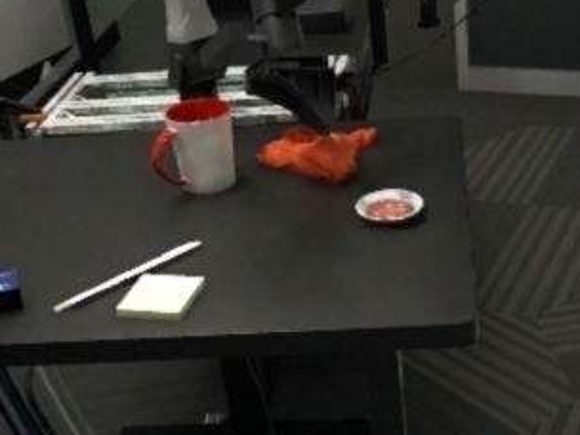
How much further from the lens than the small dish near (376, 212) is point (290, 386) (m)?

1.14

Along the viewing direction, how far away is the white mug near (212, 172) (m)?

1.52

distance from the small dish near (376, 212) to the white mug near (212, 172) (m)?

0.25

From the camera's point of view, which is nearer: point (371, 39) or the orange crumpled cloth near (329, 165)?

orange crumpled cloth near (329, 165)

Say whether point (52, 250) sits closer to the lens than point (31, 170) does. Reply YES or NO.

YES

